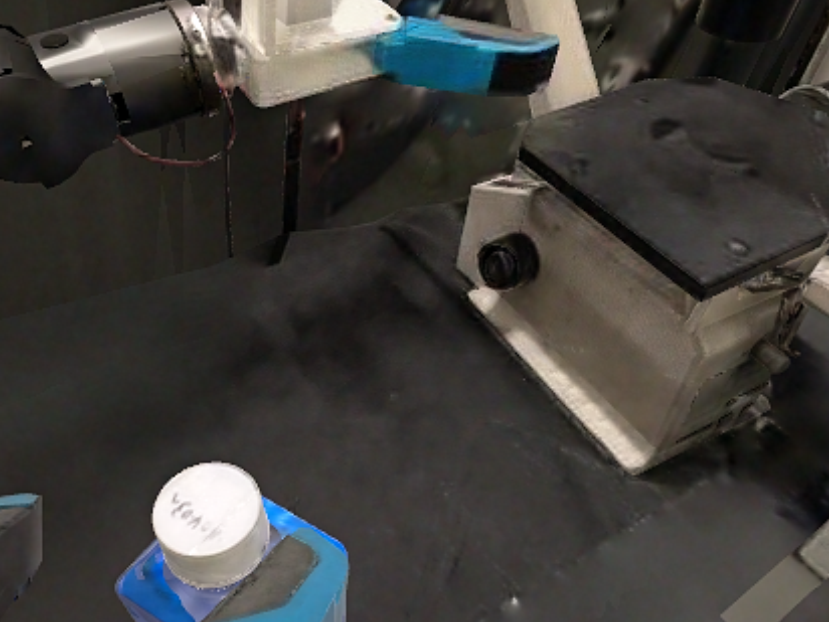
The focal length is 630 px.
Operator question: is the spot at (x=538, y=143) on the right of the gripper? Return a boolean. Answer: true
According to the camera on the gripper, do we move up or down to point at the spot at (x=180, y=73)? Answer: Go up.
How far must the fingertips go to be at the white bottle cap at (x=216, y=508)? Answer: Around 3 cm to the white bottle cap at (x=216, y=508).
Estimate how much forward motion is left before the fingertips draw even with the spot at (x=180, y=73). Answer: Looks like 16 cm.
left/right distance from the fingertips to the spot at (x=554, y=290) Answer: About 19 cm to the right.
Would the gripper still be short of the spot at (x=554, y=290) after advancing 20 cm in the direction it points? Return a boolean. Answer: true
